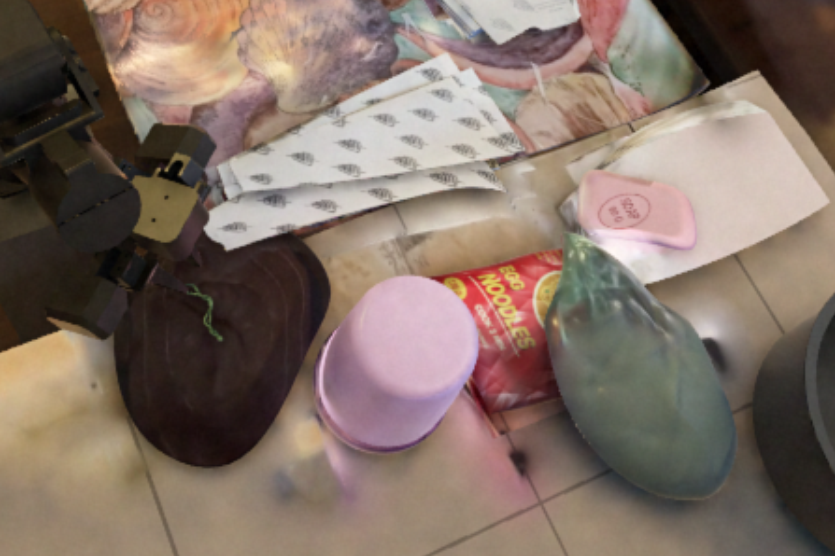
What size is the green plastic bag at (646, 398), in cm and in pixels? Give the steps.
True size: about 25.0 cm
Opposite edges: (563, 233), (697, 499)
Size in pixels = sqrt((697 - 563)^2 + (499 - 233)^2) = 298 px
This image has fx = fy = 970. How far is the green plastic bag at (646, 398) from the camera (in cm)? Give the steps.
Distance from the camera = focal length * true size / size in pixels = 970 * 25.0 / 298 = 81.4 cm
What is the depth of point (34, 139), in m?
0.644
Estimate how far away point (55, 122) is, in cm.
64.7
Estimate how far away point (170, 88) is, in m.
0.978
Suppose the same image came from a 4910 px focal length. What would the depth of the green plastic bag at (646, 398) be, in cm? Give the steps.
Distance from the camera = focal length * true size / size in pixels = 4910 * 25.0 / 298 = 411.9 cm
